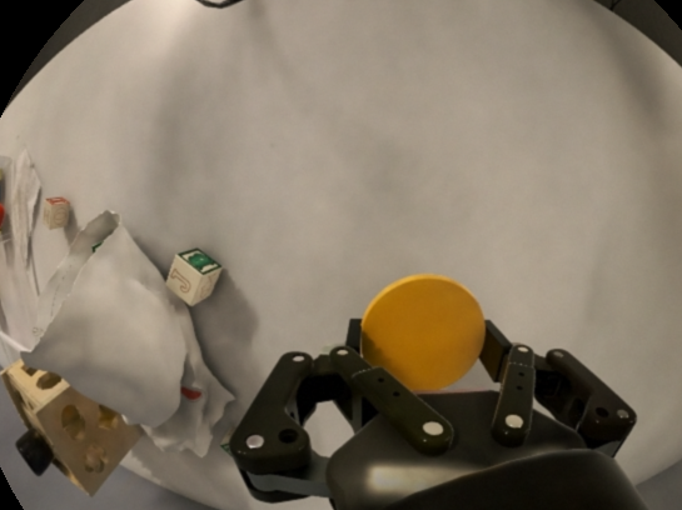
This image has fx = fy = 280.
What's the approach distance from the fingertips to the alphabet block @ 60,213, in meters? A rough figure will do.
About 0.04 meters.
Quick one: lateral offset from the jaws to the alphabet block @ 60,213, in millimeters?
396 millimeters to the left.
